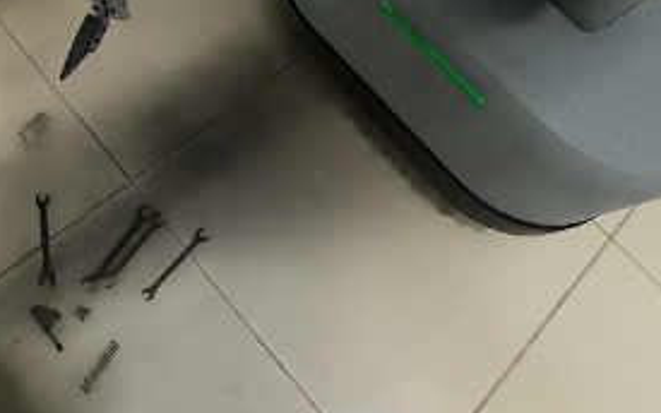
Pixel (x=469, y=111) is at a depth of 60.8cm.
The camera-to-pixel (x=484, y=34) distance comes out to 56.5cm.
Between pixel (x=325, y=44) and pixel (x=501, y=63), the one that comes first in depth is pixel (x=501, y=63).
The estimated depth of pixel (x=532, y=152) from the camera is 59.6cm.
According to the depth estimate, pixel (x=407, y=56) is 61.0cm from the camera.
